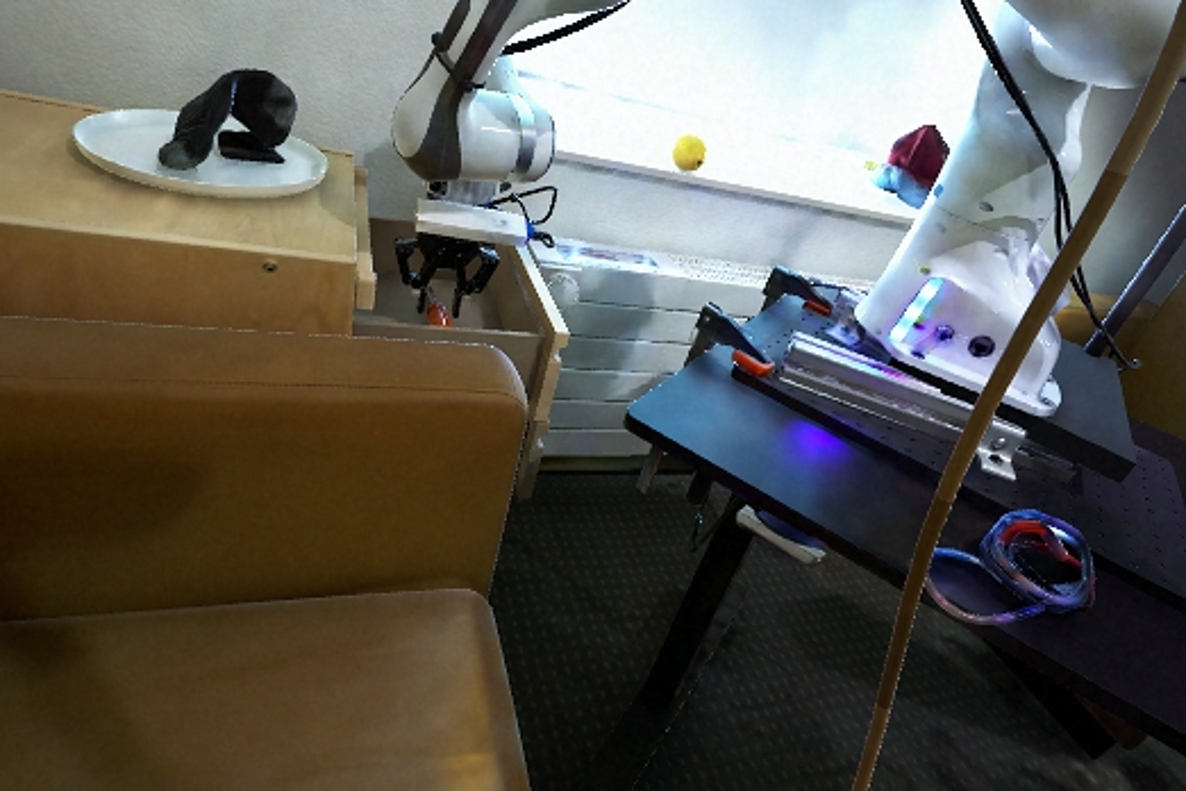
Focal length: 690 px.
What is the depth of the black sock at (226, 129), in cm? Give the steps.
Real span ≈ 9.7 cm
Endpoints: (223, 75), (229, 159)
Span in pixels = √((229 − 223)² + (159 − 75)²) = 84 px
Distance from the camera = focal length × real span / span in pixels = 690 × 9.7 / 84 = 79.7 cm
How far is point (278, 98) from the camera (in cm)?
85.3
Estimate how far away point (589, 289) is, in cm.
125.9
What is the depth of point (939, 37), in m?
1.743
